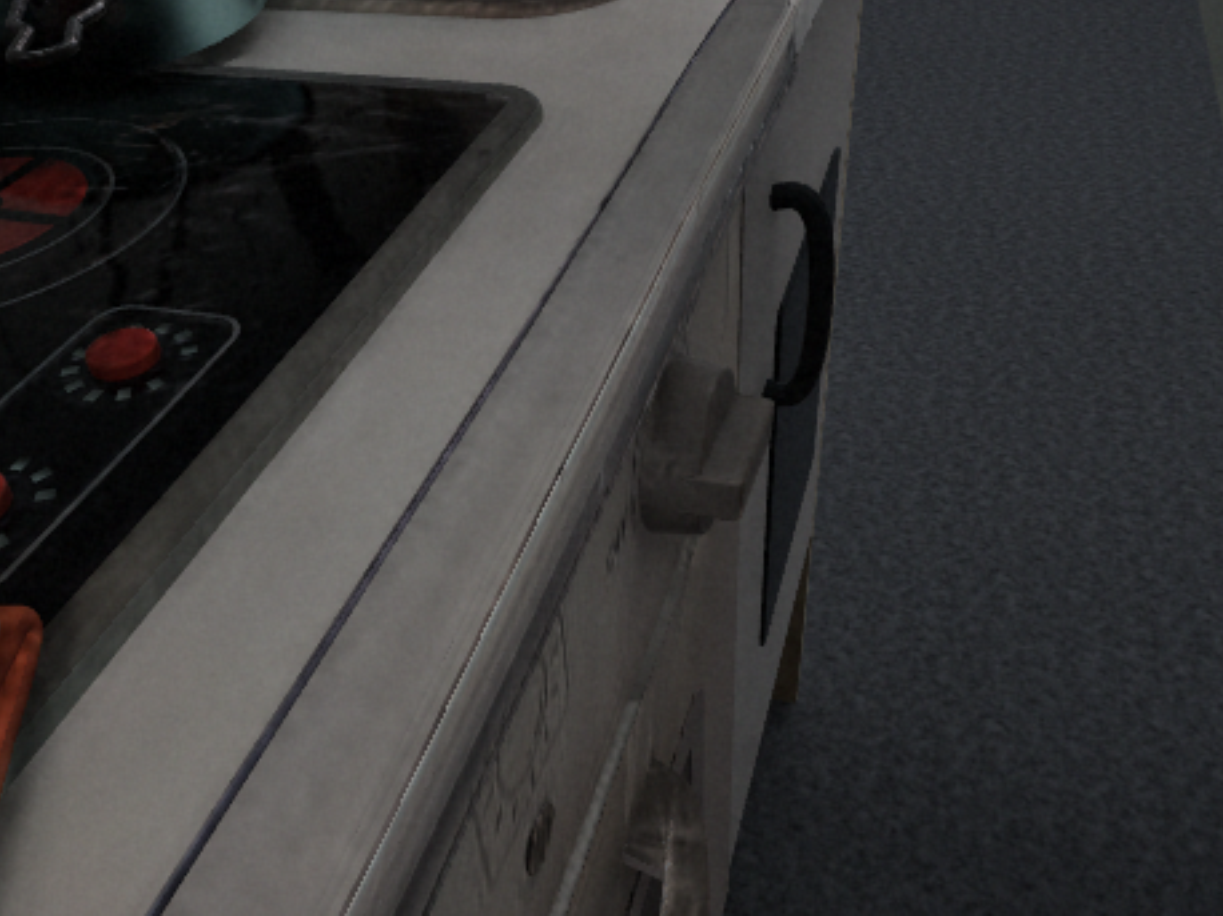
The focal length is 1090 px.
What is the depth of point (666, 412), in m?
0.240
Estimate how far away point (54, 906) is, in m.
0.115
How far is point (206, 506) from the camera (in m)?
0.156
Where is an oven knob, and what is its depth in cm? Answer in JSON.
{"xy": [684, 436], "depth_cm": 23.8}
